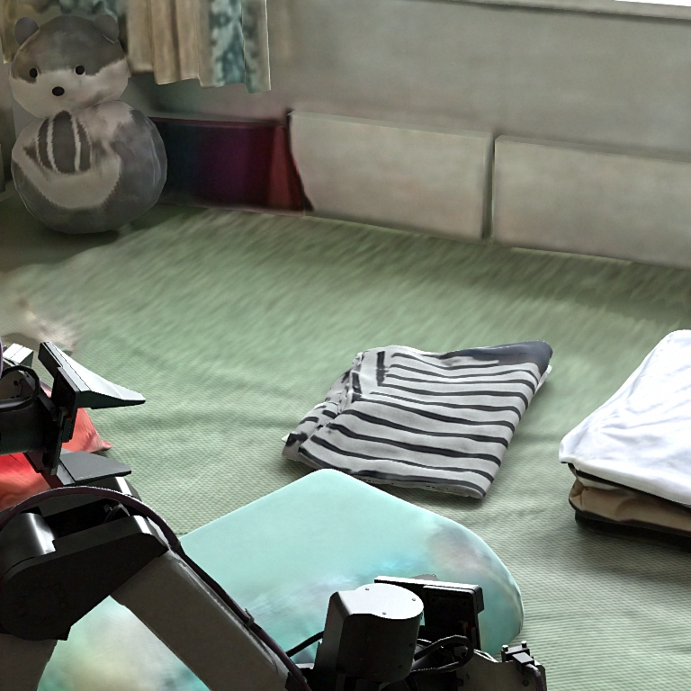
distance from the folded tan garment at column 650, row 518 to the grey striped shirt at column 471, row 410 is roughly 0.3 m
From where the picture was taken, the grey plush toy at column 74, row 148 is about 2.9 m away.
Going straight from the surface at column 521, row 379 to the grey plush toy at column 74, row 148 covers 0.9 m.
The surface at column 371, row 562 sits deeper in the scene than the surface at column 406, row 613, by 0.4 m.
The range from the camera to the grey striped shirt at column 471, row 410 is 2.3 m.
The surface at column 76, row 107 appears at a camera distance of 2.9 m.
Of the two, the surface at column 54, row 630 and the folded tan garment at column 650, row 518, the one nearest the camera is the surface at column 54, row 630.
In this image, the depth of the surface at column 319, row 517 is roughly 1.9 m.
